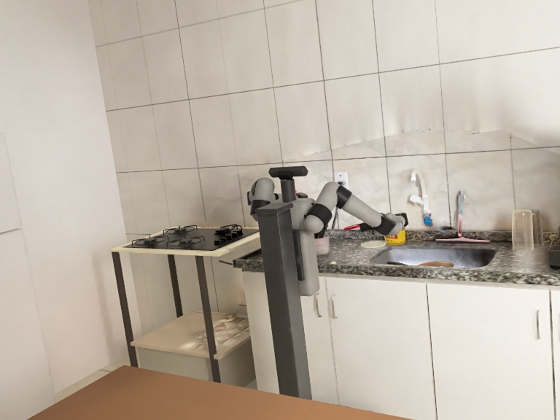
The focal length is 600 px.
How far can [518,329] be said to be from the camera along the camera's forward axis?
238.7 cm

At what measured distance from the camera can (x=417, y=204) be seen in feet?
10.025

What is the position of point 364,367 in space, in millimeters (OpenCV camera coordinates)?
(395, 737, 2807)

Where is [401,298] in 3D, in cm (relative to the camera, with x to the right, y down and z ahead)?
(53.4, 39.0, 263.3)

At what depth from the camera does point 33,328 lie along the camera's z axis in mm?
2963

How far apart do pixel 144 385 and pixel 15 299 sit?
47.28 inches

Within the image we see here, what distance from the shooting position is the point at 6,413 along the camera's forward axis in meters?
2.835

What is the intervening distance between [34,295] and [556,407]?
2.416m

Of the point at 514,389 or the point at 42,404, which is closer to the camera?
the point at 514,389

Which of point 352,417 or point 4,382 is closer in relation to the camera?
point 352,417

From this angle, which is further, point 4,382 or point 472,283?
point 4,382

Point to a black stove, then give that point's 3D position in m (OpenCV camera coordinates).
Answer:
[200, 238], at (-0.462, 0.167, 3.461)

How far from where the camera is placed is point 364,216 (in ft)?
8.225

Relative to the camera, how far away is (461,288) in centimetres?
247.7

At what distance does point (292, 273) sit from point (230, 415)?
826mm

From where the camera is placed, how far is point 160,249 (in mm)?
3373

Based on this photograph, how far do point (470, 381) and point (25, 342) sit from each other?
6.858ft

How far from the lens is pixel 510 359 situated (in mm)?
2431

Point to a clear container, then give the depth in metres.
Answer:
[520, 235], 2.671 metres
